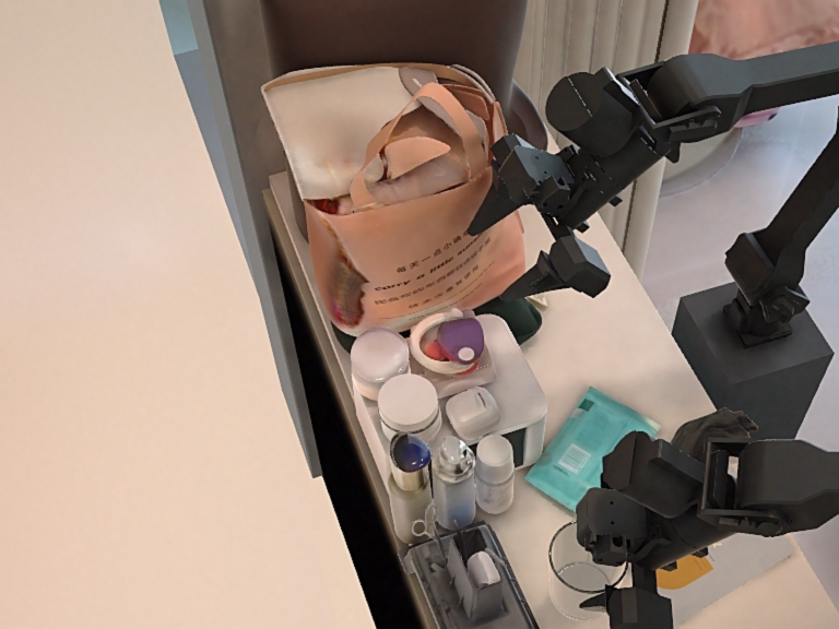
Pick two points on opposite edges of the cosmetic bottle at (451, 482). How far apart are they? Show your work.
Physical span ≈ 4.4 cm
Endpoints: (432, 482), (473, 482)
Apparent span = 473 - 432 = 41 px
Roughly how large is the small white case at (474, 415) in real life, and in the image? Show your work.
Physical span ≈ 5.2 cm
Endpoints: (463, 392), (484, 434)
Apparent span = √((484 - 463)² + (434 - 392)²) = 47 px
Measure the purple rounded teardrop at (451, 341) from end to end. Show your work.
Physical span ≈ 8.2 cm
Endpoints: (411, 354), (482, 332)
Apparent span = √((482 - 411)² + (354 - 332)²) = 74 px
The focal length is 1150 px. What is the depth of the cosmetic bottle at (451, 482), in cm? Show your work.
Depth = focal length × physical span / apparent span = 1150 × 4.4 / 41 = 123.4 cm
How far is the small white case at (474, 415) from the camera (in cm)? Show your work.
Depth = focal length × physical span / apparent span = 1150 × 5.2 / 47 = 127.2 cm
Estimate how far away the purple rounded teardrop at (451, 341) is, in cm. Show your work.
Depth = focal length × physical span / apparent span = 1150 × 8.2 / 74 = 127.4 cm
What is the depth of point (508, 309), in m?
1.408
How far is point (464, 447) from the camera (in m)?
1.186
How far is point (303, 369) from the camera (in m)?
1.930
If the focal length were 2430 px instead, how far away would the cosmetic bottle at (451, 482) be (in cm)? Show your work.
Depth = focal length × physical span / apparent span = 2430 × 4.4 / 41 = 260.8 cm
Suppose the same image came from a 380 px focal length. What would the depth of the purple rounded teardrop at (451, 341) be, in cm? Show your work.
Depth = focal length × physical span / apparent span = 380 × 8.2 / 74 = 42.1 cm
